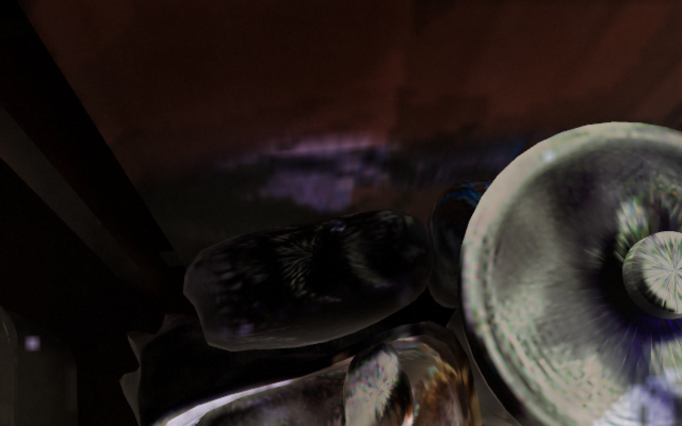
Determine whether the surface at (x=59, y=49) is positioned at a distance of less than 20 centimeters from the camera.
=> No.
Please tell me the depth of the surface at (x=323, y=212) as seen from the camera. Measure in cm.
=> ~74.5 centimeters.
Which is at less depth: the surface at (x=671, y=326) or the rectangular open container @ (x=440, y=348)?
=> The surface at (x=671, y=326).
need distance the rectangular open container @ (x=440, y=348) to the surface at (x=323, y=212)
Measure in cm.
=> ~22.6 centimeters.
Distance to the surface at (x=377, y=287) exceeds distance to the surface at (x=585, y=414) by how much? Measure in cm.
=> ~14.8 centimeters.
